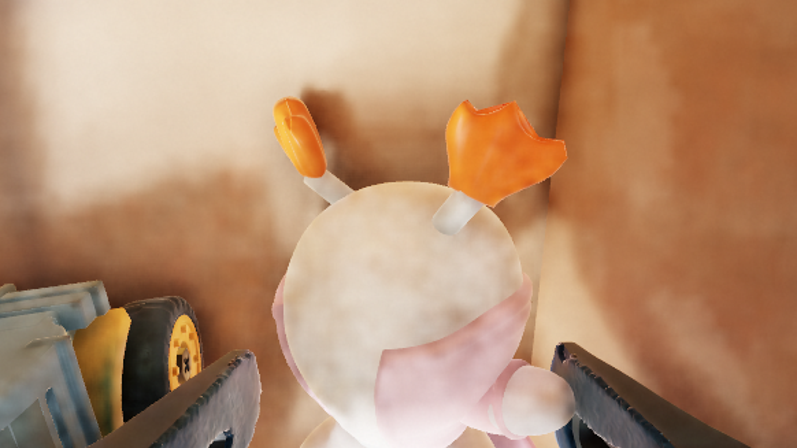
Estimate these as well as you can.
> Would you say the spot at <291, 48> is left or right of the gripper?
Left.
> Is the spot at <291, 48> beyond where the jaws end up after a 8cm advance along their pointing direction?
No.
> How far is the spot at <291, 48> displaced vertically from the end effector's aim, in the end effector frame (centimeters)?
Up: 6.3cm.
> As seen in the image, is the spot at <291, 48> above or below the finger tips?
Above.
